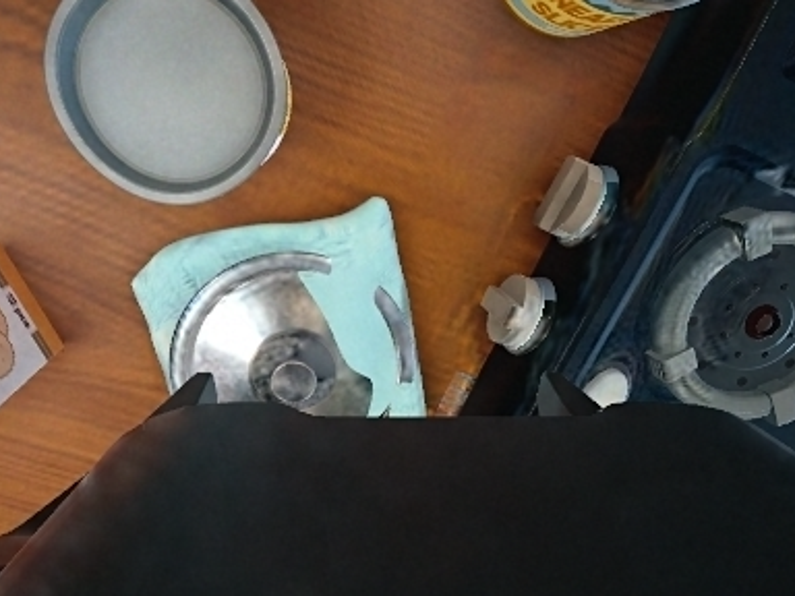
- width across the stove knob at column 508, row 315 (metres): 0.020
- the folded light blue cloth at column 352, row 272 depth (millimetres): 213
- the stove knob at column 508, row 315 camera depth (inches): 8.2
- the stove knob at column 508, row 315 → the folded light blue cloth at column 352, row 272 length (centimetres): 6.2
